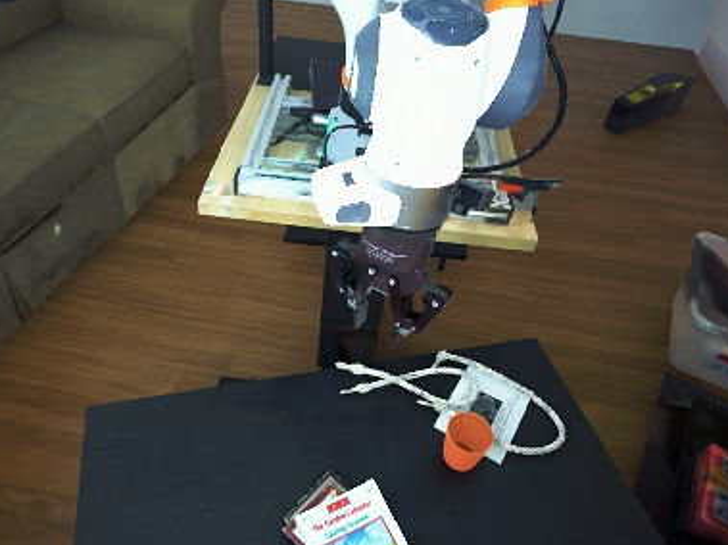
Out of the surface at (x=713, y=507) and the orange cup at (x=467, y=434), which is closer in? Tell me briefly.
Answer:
Going with the orange cup at (x=467, y=434).
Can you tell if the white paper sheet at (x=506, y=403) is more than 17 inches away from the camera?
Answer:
Yes
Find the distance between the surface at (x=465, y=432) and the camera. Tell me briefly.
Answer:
Roughly 38.3 inches.
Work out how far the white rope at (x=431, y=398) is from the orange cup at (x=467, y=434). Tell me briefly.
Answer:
~3.8 inches
